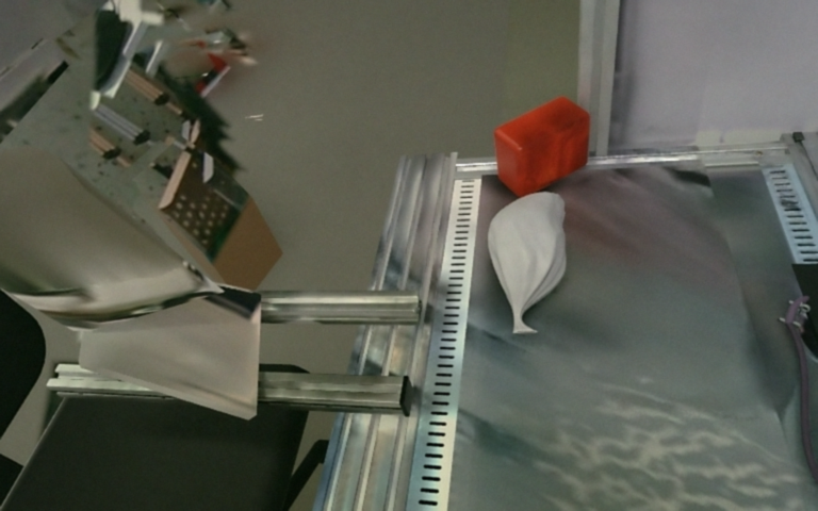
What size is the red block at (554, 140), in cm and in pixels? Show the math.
True span ≈ 12.9 cm
Edges: (497, 169), (590, 122)
Span in the image = √((590 - 497)² + (169 - 122)²) = 104 px
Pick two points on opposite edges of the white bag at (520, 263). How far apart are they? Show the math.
True span ≈ 8.0 cm
Edges: (493, 263), (565, 263)
Span in the image = 565 - 493 = 72 px
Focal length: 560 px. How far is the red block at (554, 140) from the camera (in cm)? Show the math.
Depth = focal length × true span / span in the image = 560 × 12.9 / 104 = 69.5 cm
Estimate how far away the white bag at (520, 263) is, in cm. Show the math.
Depth = focal length × true span / span in the image = 560 × 8.0 / 72 = 62.2 cm
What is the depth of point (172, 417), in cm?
91.2
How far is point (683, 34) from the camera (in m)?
0.65
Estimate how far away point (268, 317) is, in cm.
67.6
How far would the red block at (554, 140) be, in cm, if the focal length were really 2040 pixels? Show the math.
Depth = focal length × true span / span in the image = 2040 × 12.9 / 104 = 253.0 cm
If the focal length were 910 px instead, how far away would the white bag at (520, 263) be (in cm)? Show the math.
Depth = focal length × true span / span in the image = 910 × 8.0 / 72 = 101.1 cm
